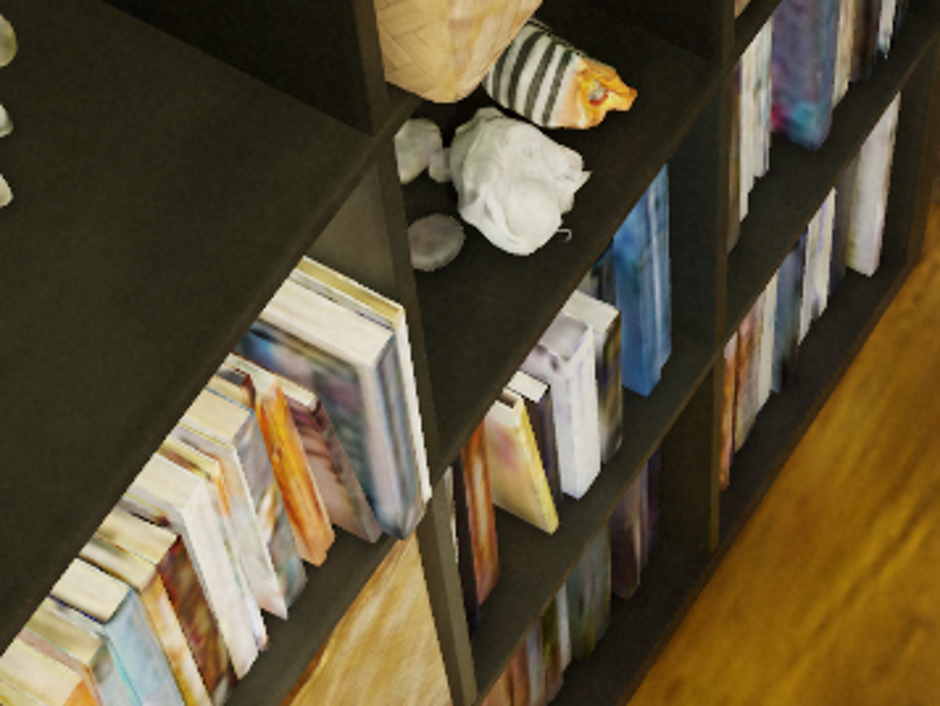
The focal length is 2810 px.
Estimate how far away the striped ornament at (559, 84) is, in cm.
181.8
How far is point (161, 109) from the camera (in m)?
1.397
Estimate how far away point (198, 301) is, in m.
1.349
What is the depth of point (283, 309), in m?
1.512
